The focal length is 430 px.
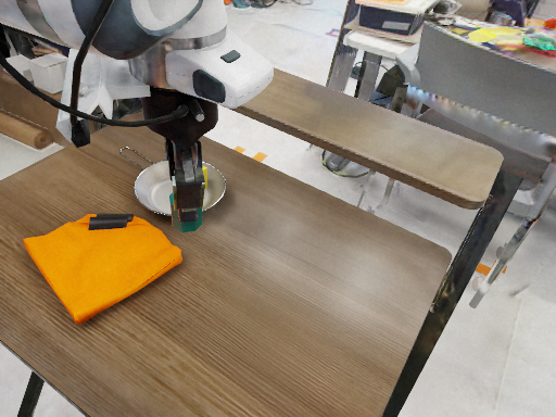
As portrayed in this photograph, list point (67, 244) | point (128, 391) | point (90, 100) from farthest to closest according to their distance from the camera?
1. point (67, 244)
2. point (128, 391)
3. point (90, 100)

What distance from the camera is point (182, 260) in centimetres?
57.2

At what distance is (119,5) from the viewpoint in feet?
0.800

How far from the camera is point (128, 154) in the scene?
73.0cm

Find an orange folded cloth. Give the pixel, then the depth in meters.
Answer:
(131, 252), 0.551 meters

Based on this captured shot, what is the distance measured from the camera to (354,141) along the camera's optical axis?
1.920 ft

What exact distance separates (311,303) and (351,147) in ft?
0.697

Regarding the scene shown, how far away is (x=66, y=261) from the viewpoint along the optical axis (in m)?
0.532

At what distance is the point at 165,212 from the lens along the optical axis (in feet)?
2.078

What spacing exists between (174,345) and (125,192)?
279mm

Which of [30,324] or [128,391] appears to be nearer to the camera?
[128,391]

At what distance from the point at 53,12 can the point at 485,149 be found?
1.832 ft

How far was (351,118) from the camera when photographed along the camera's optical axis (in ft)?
2.078

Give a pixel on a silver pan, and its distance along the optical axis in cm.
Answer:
(154,179), 67.4 cm

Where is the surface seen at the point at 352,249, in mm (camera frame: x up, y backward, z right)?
(-59, -615, 107)

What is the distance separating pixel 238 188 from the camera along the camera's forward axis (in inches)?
27.21

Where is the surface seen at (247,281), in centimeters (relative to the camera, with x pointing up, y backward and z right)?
(-9.5, -55.5, -4.0)

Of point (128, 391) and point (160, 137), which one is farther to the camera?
point (160, 137)

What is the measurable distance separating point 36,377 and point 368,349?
80.1cm
